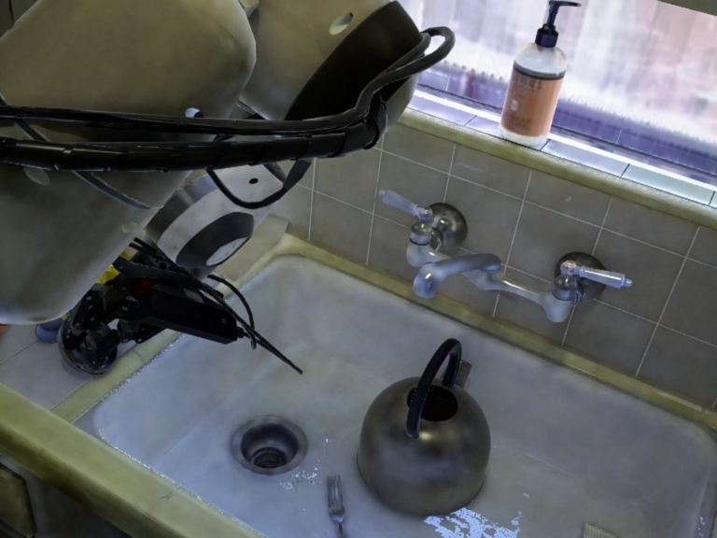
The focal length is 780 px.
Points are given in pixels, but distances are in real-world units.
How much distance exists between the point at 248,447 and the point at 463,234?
0.46 m

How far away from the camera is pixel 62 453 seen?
0.89m

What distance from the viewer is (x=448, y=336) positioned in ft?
3.96

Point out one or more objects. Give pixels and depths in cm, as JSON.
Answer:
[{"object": "faucet handle", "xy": [567, 267], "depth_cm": 96.8}, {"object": "steel teapot", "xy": [445, 433], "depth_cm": 105.7}, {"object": "soap bottle", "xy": [534, 61], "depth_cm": 98.1}, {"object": "faucet spout", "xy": [429, 276], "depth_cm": 91.2}, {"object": "silver fork", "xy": [338, 512], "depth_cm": 108.5}]

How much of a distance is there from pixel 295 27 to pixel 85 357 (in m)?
0.71

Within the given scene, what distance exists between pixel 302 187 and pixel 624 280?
53.2cm

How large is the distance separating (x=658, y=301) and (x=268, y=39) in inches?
30.62

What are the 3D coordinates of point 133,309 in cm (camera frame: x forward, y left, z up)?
(97.1, 27.8, -5.0)

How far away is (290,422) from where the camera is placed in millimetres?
1215

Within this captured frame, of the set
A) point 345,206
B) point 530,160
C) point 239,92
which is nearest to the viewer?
point 239,92

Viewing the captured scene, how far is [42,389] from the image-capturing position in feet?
3.21

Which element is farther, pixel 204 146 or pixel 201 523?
pixel 201 523

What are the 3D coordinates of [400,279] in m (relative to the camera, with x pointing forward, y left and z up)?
(1.244, -0.066, -0.017)

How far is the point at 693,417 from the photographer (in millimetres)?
1075

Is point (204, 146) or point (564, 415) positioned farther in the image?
point (564, 415)

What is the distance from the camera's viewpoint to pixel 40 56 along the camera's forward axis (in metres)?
0.35

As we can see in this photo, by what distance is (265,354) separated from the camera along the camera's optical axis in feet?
4.30

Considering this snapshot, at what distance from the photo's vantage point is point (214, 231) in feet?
2.59
